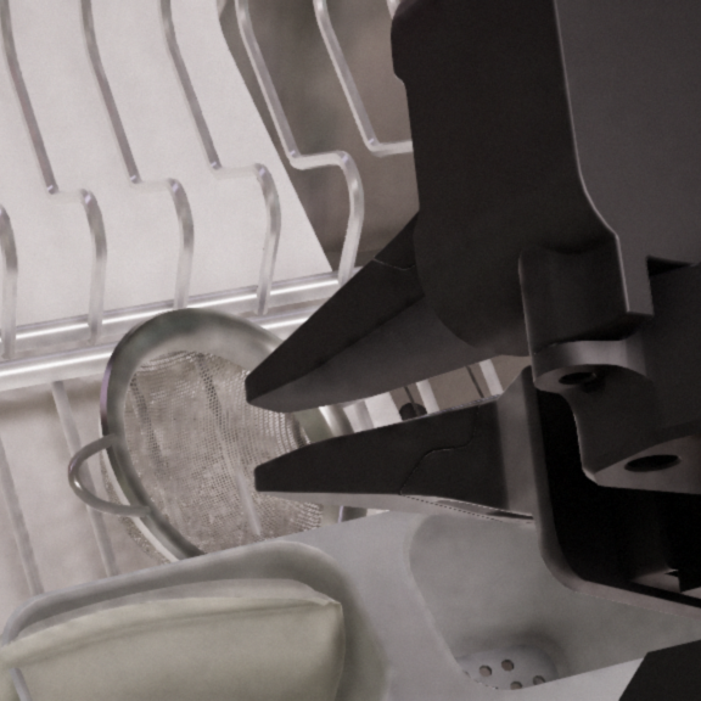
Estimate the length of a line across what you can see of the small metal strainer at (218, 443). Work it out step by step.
Real span ≈ 6.3 cm
Endpoints: (187, 308), (242, 542)
Span in pixels = √((242 − 187)² + (542 − 308)²) = 240 px
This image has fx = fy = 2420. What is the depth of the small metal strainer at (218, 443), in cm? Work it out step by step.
Distance from the camera = focal length × real span / span in pixels = 2420 × 6.3 / 240 = 63.5 cm
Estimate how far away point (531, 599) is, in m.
0.587
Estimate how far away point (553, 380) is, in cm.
26.1
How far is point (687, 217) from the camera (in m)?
0.262
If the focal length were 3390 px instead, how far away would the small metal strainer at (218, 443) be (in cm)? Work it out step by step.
Distance from the camera = focal length × real span / span in pixels = 3390 × 6.3 / 240 = 89.0 cm
